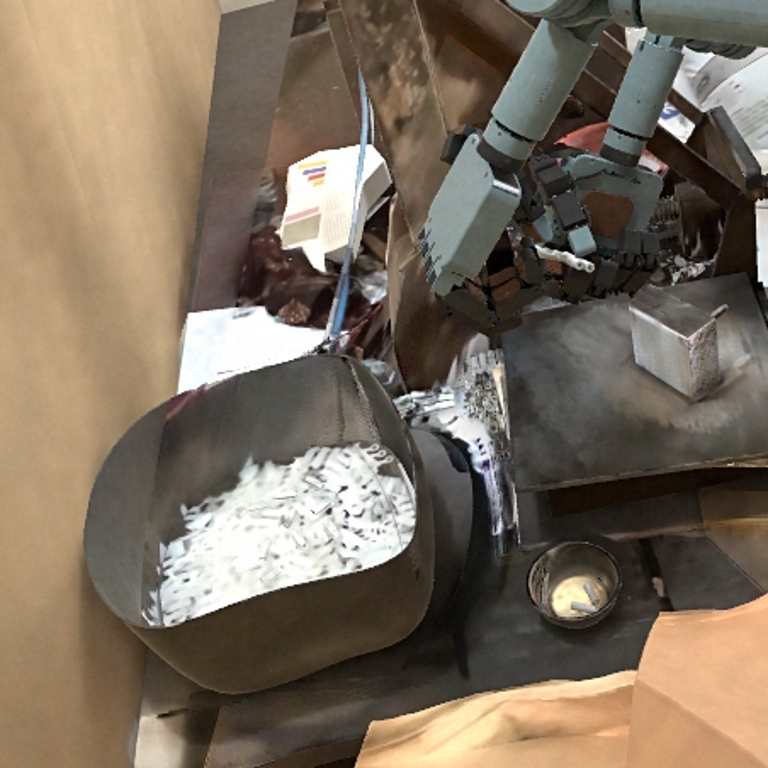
**The dark basin at 316,413 — how wide is it in reality?**
0.4 metres.

**Say the depth of the grey steel block at 690,342.**
1.2 metres.

